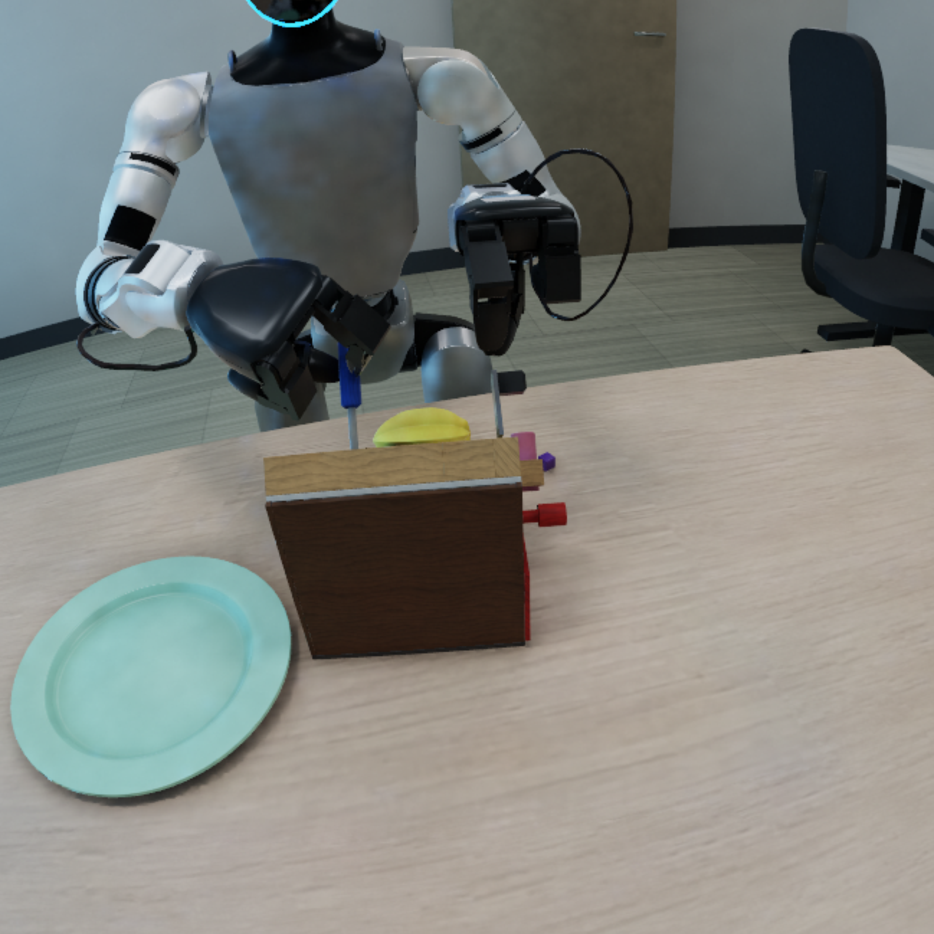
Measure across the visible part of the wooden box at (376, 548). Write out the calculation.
Physical size ≈ 17.0 cm
Edge pixels: (286, 577), (522, 503)
Size in the image = √((522 - 286)² + (577 - 503)²) = 247 px
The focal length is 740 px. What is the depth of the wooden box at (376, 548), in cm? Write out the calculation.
Depth = focal length · physical size / size in the image = 740 · 17.0 / 247 = 50.9 cm
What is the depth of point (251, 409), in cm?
221.6
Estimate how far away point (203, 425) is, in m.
2.160
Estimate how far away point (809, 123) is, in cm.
157.5
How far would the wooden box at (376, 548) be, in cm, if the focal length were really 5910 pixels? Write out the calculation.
Depth = focal length · physical size / size in the image = 5910 · 17.0 / 247 = 406.8 cm
